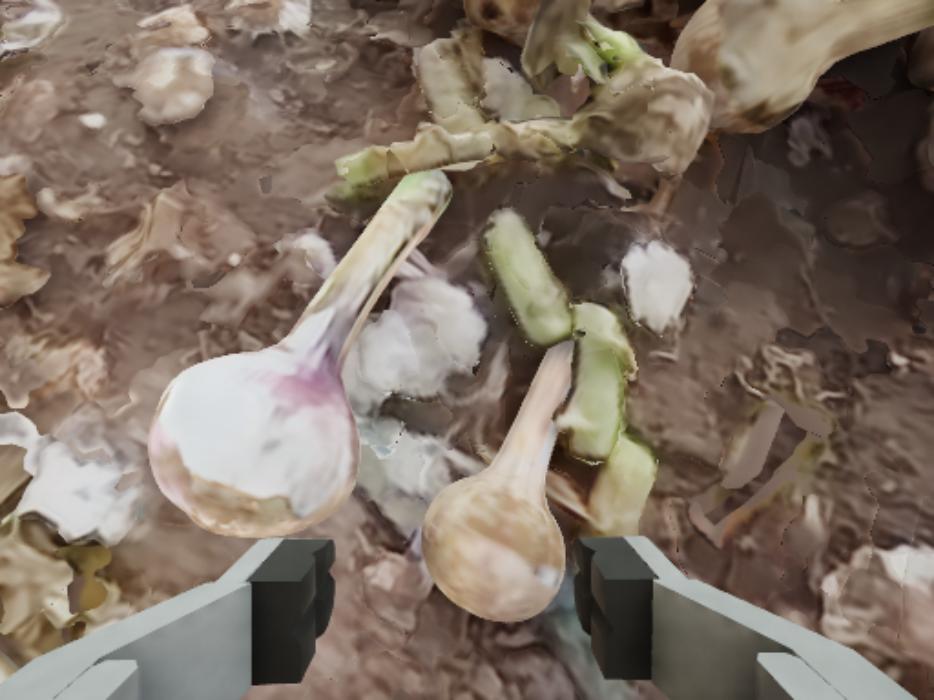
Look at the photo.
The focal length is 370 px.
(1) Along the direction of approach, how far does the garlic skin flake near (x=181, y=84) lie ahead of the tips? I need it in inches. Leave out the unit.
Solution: 3.0
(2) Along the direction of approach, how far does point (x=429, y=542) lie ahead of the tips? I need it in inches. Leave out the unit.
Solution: 0.7
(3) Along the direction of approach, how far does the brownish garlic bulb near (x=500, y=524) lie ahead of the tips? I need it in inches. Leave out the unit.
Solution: 0.4
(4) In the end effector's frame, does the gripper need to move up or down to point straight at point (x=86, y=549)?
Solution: down
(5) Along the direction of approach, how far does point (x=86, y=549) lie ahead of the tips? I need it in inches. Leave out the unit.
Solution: 1.6
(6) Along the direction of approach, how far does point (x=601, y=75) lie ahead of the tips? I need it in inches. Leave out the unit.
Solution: 1.4
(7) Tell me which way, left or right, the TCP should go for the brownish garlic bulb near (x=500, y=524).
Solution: right
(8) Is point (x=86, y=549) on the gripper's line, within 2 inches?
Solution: no
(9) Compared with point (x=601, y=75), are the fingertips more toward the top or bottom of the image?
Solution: bottom
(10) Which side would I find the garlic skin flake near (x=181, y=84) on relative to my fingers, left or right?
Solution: left
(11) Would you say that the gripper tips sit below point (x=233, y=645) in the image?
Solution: no
